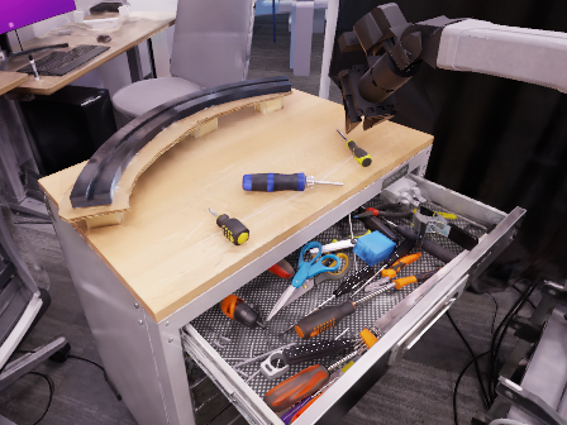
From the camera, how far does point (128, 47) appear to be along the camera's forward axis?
2192 millimetres

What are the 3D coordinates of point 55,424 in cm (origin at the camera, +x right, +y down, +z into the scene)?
(-73.7, 66.5, 127.6)

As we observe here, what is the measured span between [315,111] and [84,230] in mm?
632

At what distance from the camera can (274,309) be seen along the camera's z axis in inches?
28.91

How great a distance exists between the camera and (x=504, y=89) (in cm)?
147.9

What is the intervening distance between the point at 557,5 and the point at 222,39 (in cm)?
128.9

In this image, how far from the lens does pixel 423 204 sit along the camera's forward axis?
0.994 meters

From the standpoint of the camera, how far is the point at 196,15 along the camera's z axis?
6.800ft

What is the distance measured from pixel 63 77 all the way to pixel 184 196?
4.684ft

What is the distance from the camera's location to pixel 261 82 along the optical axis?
104.8 centimetres

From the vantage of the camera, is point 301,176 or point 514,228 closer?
point 301,176

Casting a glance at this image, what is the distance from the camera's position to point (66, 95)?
2.082 m

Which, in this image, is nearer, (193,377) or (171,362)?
(171,362)

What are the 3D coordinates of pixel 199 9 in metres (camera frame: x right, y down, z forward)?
(-0.447, -1.024, 2.045)

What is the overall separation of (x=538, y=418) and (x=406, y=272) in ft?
0.919

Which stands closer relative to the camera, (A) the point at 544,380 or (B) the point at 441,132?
(A) the point at 544,380

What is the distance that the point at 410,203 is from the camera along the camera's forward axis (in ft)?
3.152

